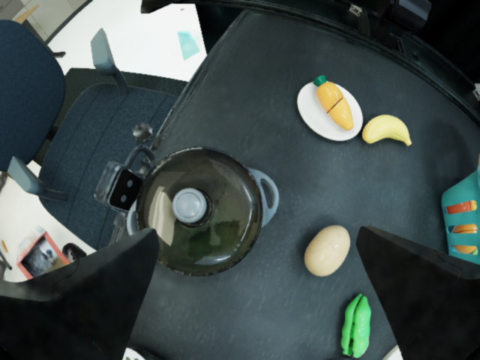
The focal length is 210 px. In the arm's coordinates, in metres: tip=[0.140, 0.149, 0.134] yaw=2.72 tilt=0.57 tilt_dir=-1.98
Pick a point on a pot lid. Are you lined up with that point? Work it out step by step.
Pot lid: pixel (211, 195)
Spot straight below the gripper: (252, 238)
Error right in the image ≈ -0.033 m
Error up in the image ≈ 0.035 m
Image right, in the arm's axes = (cos(yaw), sin(yaw)) = (cos(2.72), sin(2.72)) = (-0.912, 0.409)
Image up, in the arm's axes = (-sin(yaw), cos(yaw)) = (-0.409, -0.912)
Move = error right × image right + error up × image up = -0.033 × (-0.912, 0.409) + 0.035 × (-0.409, -0.912) = (0.016, -0.045) m
Target = tip + move = (0.140, 0.149) + (0.016, -0.045) = (0.156, 0.104) m
Distance to move = √(0.016² + (-0.045)²) = 0.048 m
Lined up (within 0.02 m)? 0.048 ≥ 0.02, so no
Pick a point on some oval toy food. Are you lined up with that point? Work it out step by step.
Oval toy food: pixel (328, 250)
Spot straight below the gripper: (252, 238)
Error right in the image ≈ 0.074 m
Error up in the image ≈ -0.015 m
Image right, in the arm's axes = (cos(yaw), sin(yaw)) = (cos(2.72), sin(2.72)) = (-0.912, 0.409)
Image up, in the arm's axes = (-sin(yaw), cos(yaw)) = (-0.409, -0.912)
Move = error right × image right + error up × image up = 0.074 × (-0.912, 0.409) + (-0.015) × (-0.409, -0.912) = (-0.061, 0.044) m
Target = tip + move = (0.140, 0.149) + (-0.061, 0.044) = (0.079, 0.193) m
Distance to move = √((-0.061)² + 0.044²) = 0.075 m
Lined up (within 0.02 m)? 0.075 ≥ 0.02, so no
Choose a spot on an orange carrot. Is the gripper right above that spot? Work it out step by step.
Orange carrot: pixel (328, 96)
Spot straight below the gripper: (252, 238)
Error right in the image ≈ 0.101 m
Error up in the image ≈ 0.166 m
Image right, in the arm's axes = (cos(yaw), sin(yaw)) = (cos(2.72), sin(2.72)) = (-0.912, 0.409)
Image up, in the arm's axes = (-sin(yaw), cos(yaw)) = (-0.409, -0.912)
Move = error right × image right + error up × image up = 0.101 × (-0.912, 0.409) + 0.166 × (-0.409, -0.912) = (-0.160, -0.110) m
Target = tip + move = (0.140, 0.149) + (-0.160, -0.110) = (-0.020, 0.039) m
Distance to move = √((-0.160)² + (-0.110)²) = 0.194 m
Lined up (within 0.02 m)? 0.194 ≥ 0.02, so no
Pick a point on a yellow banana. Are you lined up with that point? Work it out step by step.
Yellow banana: pixel (380, 123)
Spot straight below the gripper: (252, 238)
Error right in the image ≈ 0.180 m
Error up in the image ≈ 0.137 m
Image right, in the arm's axes = (cos(yaw), sin(yaw)) = (cos(2.72), sin(2.72)) = (-0.912, 0.409)
Image up, in the arm's axes = (-sin(yaw), cos(yaw)) = (-0.409, -0.912)
Move = error right × image right + error up × image up = 0.180 × (-0.912, 0.409) + 0.137 × (-0.409, -0.912) = (-0.220, -0.051) m
Target = tip + move = (0.140, 0.149) + (-0.220, -0.051) = (-0.080, 0.098) m
Distance to move = √((-0.220)² + (-0.051)²) = 0.226 m
Lined up (within 0.02 m)? 0.226 ≥ 0.02, so no
